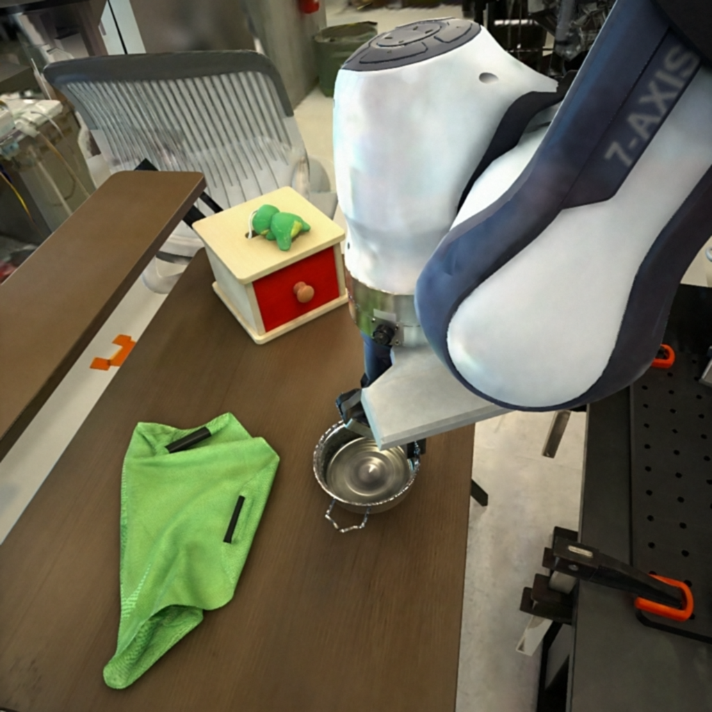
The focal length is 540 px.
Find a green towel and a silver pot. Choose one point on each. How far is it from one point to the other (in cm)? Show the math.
Green towel: at (224, 487), depth ~ 54.8 cm
Silver pot: at (361, 491), depth ~ 51.4 cm
Offset across the image ~ 13.8 cm
Depth offset = 54.8 - 51.4 = 3.4 cm
Distance = sqrt(offset across the image**2 + depth offset**2) = sqrt(13.8**2 + 3.4**2) = 14.2 cm
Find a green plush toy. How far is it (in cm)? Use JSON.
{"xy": [268, 214], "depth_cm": 65.6}
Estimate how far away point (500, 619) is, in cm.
111.3
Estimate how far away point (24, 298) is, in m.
0.600
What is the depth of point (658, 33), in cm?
14.5
